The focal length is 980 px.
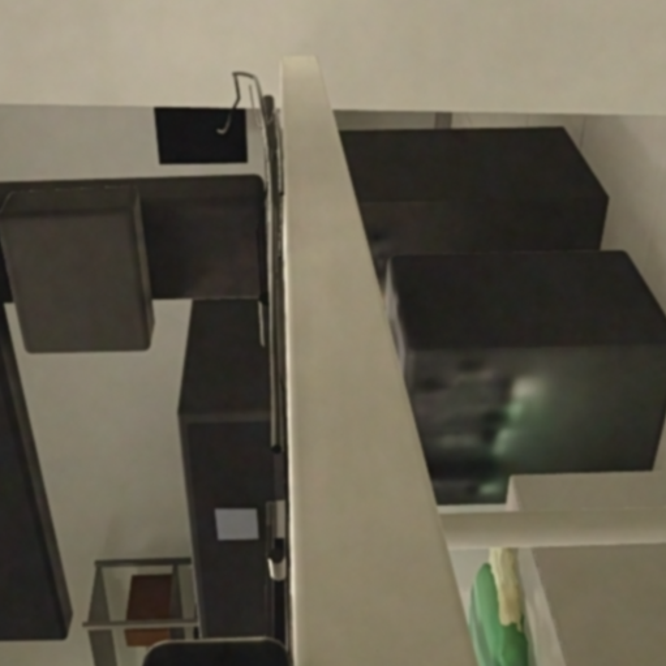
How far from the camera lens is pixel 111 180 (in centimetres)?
54.2

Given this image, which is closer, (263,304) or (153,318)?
(263,304)

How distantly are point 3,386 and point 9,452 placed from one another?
0.048 metres

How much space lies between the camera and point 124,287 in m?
0.504

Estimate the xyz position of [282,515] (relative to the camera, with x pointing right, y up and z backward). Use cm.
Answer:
(-3.9, -13.9, -74.9)

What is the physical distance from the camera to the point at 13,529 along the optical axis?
1.945 feet

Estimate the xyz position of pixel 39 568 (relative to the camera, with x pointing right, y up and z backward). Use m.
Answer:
(-0.183, -0.147, -0.613)

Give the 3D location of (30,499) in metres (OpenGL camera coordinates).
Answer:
(-0.179, -0.099, -0.580)

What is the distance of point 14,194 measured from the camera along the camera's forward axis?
1.632 ft

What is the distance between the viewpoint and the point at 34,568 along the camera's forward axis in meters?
0.612

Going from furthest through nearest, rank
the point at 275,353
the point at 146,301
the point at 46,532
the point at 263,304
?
the point at 46,532 > the point at 146,301 > the point at 263,304 > the point at 275,353

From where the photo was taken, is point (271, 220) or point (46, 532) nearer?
point (271, 220)

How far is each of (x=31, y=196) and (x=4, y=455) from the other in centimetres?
15.8

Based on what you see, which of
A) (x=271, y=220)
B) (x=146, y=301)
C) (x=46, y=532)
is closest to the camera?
(x=271, y=220)

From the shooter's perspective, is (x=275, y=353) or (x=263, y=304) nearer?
(x=275, y=353)

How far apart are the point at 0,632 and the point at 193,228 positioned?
315 mm

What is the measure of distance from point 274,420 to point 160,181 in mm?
389

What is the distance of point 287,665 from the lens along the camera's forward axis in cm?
9.2

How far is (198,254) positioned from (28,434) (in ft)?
0.489

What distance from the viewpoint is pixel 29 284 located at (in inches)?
19.73

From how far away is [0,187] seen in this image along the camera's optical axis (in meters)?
0.538

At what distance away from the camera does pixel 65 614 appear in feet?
2.130

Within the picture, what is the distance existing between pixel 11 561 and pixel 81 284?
20.9 centimetres
